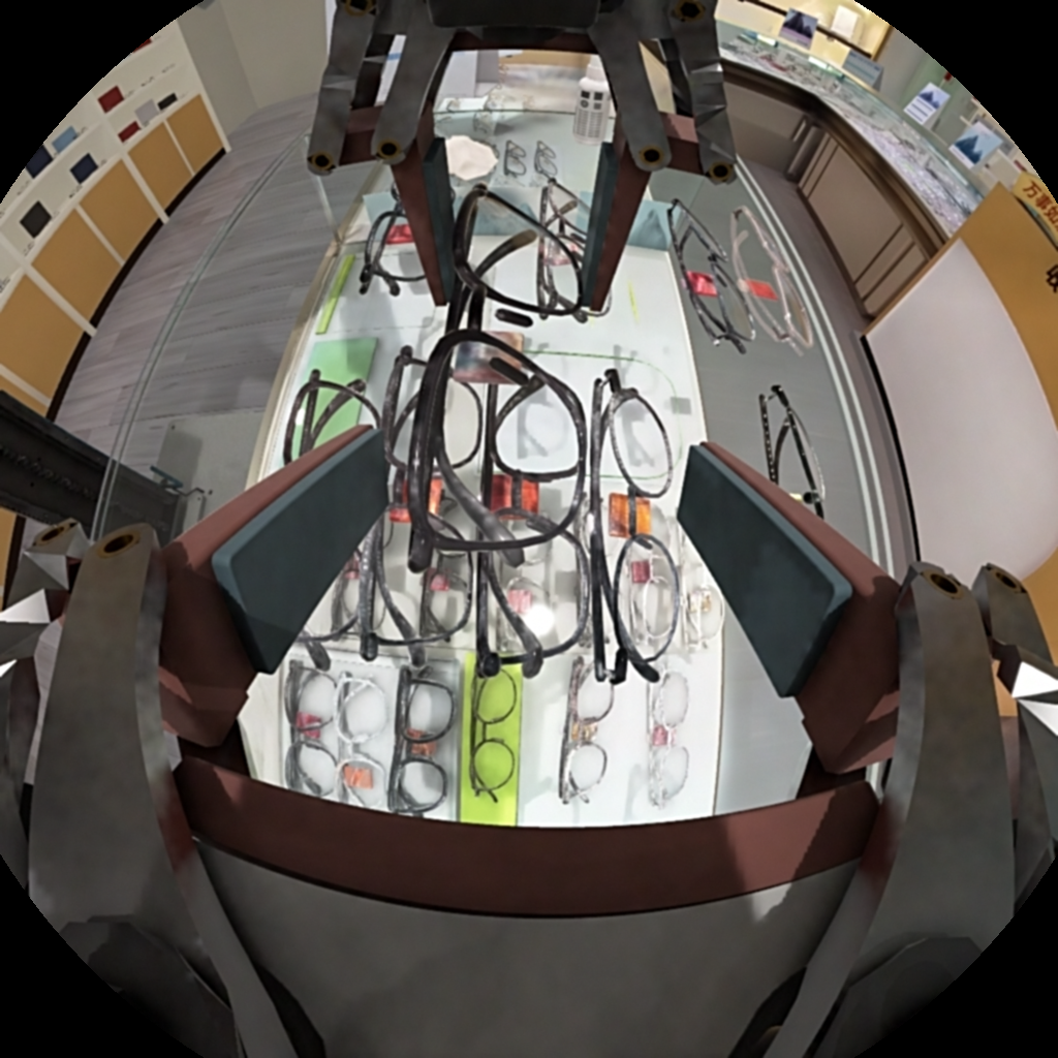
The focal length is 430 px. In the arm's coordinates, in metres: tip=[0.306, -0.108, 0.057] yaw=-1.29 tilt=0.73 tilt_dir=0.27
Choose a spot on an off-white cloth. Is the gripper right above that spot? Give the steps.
Off-white cloth: at (461, 165)
Where the gripper would land: (534, 467)
Error right in the picture ≈ -0.073 m
Error up in the picture ≈ 0.319 m
Picture right, in the arm's axes = (cos(yaw), sin(yaw)) = (cos(-1.29), sin(-1.29)) = (0.277, -0.961)
Picture up, in the arm's axes = (-sin(yaw), cos(yaw)) = (0.961, 0.277)
Move = error right × picture right + error up × picture up = -0.073 × (0.277, -0.961) + 0.319 × (0.961, 0.277) = (0.286, 0.159) m
New position = tip + move = (0.306, -0.108) + (0.286, 0.159) = (0.592, 0.051) m
Distance to move = √(0.286² + 0.159²) = 0.327 m
Lined up (within 0.02 m)? 0.327 ≥ 0.02, so no
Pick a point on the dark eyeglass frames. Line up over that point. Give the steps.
Dark eyeglass frames: at (646, 621)
Where the gripper would land: (534, 467)
Error right in the picture ≈ 0.051 m
Error up in the picture ≈ -0.036 m
Picture right, in the arm's axes = (cos(yaw), sin(yaw)) = (cos(-1.29), sin(-1.29)) = (0.277, -0.961)
Picture up, in the arm's axes = (-sin(yaw), cos(yaw)) = (0.961, 0.277)
Move = error right × picture right + error up × picture up = 0.051 × (0.277, -0.961) + (-0.036) × (0.961, 0.277) = (-0.020, -0.059) m
New position = tip + move = (0.306, -0.108) + (-0.020, -0.059) = (0.286, -0.167) m
Distance to move = √((-0.020)² + (-0.059)²) = 0.062 m
Lined up to begin with (within 0.02 m)? 0.062 ≥ 0.02, so no
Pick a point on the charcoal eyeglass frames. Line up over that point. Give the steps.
Charcoal eyeglass frames: at (729, 306)
Where the gripper would land: (534, 467)
Error right in the picture ≈ 0.116 m
Error up in the picture ≈ 0.149 m
Picture right, in the arm's axes = (cos(yaw), sin(yaw)) = (cos(-1.29), sin(-1.29)) = (0.277, -0.961)
Picture up, in the arm's axes = (-sin(yaw), cos(yaw)) = (0.961, 0.277)
Move = error right × picture right + error up × picture up = 0.116 × (0.277, -0.961) + 0.149 × (0.961, 0.277) = (0.175, -0.070) m
New position = tip + move = (0.306, -0.108) + (0.175, -0.070) = (0.481, -0.178) m
Distance to move = √(0.175² + (-0.070)²) = 0.188 m
Lined up to begin with (within 0.02 m)? 0.188 ≥ 0.02, so no
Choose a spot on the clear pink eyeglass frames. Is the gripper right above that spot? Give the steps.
Clear pink eyeglass frames: at (790, 294)
Where the gripper would land: (534, 467)
Error right in the picture ≈ 0.170 m
Error up in the picture ≈ 0.174 m
Picture right, in the arm's axes = (cos(yaw), sin(yaw)) = (cos(-1.29), sin(-1.29)) = (0.277, -0.961)
Picture up, in the arm's axes = (-sin(yaw), cos(yaw)) = (0.961, 0.277)
Move = error right × picture right + error up × picture up = 0.170 × (0.277, -0.961) + 0.174 × (0.961, 0.277) = (0.214, -0.115) m
New position = tip + move = (0.306, -0.108) + (0.214, -0.115) = (0.520, -0.223) m
Distance to move = √(0.214² + (-0.115)²) = 0.243 m
Lined up (within 0.02 m)? 0.243 ≥ 0.02, so no
